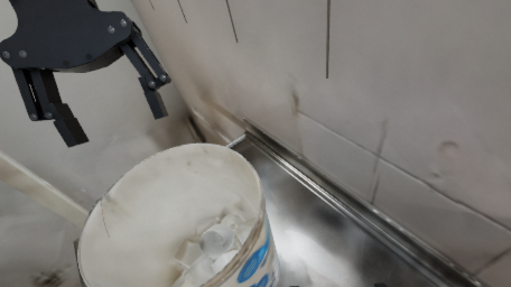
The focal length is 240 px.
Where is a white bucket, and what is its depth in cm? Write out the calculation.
Location: (126, 240)
Edges: (90, 209), (276, 252)
Size in pixels = sqrt((276 - 90)^2 + (252 - 209)^2) = 191 px
Real size ≈ 25.6 cm
Distance = focal length * real size / size in pixels = 240 * 25.6 / 191 = 32.2 cm
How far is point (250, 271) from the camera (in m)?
0.29
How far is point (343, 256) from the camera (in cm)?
48.5
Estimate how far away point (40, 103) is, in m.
0.18
